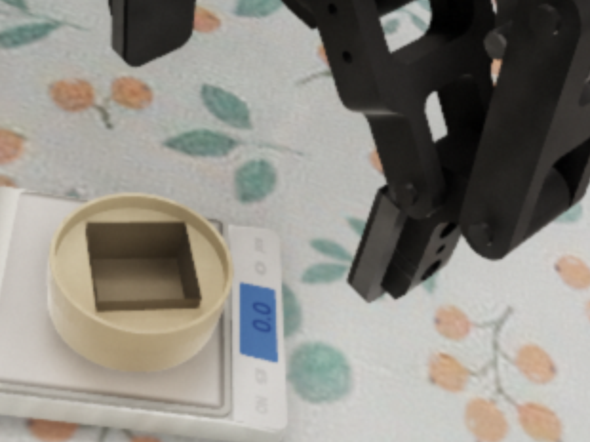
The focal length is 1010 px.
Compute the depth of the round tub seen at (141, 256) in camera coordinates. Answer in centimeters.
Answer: About 40.7 cm.
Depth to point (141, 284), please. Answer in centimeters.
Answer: Looks like 39.9 cm.
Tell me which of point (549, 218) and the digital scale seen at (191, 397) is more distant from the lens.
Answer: the digital scale seen at (191, 397)
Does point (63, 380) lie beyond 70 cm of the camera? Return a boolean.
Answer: false
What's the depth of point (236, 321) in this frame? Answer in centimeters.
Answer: About 41.1 cm from the camera.
